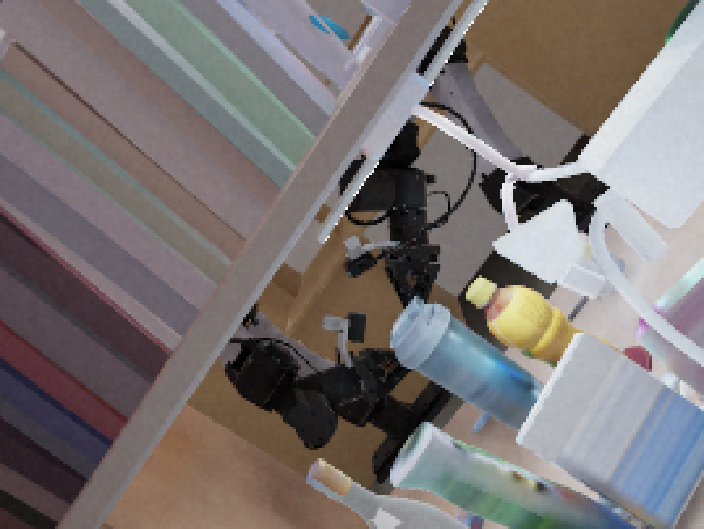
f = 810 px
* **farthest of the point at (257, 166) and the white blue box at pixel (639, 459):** white blue box at pixel (639, 459)
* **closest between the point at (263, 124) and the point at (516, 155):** point at (263, 124)
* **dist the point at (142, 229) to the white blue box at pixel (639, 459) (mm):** 484
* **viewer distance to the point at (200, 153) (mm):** 624
